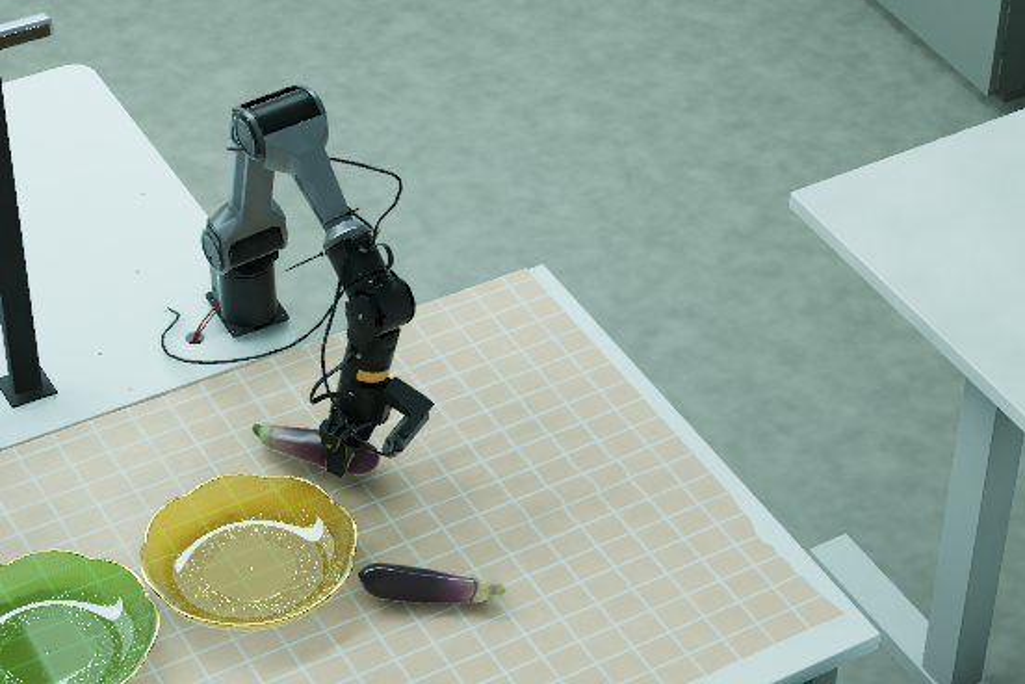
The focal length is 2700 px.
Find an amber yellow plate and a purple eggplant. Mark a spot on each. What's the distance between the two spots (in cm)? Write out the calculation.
Amber yellow plate: pixel (262, 538), depth ≈ 318.7 cm
Purple eggplant: pixel (298, 441), depth ≈ 326.0 cm
Difference across the image ≈ 11.4 cm
Depth difference = 326.0 - 318.7 = 7.3 cm
Total distance = √(difference across the image² + depth difference²) = √(11.4² + 7.3²) = 13.5 cm
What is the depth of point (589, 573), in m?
3.18
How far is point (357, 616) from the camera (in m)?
3.10
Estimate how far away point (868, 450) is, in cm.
447.7
